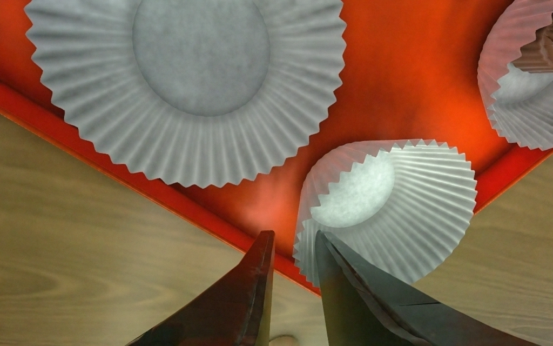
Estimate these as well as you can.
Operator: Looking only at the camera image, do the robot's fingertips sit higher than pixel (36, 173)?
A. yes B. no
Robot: B
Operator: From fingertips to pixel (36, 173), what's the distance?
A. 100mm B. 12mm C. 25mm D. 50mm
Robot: A
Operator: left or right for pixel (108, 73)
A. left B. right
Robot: A
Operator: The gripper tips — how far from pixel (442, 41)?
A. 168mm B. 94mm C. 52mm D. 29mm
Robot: B
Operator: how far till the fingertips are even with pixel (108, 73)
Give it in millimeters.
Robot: 16mm
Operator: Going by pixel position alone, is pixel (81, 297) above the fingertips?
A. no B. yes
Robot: A
